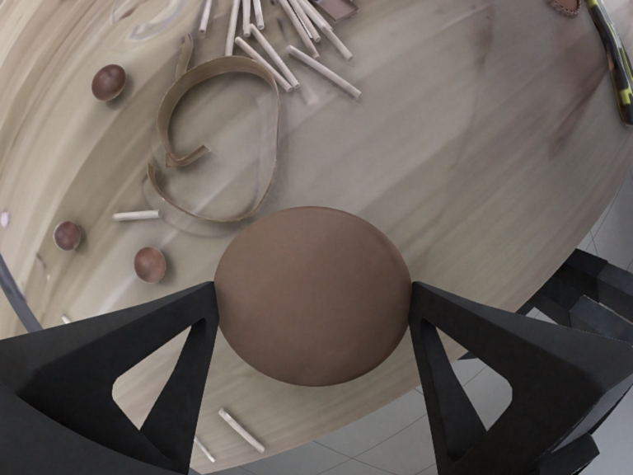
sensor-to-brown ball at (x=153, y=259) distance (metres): 0.146
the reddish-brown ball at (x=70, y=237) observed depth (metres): 0.142
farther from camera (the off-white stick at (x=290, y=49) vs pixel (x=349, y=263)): off-white stick at (x=290, y=49)
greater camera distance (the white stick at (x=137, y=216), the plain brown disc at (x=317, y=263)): white stick
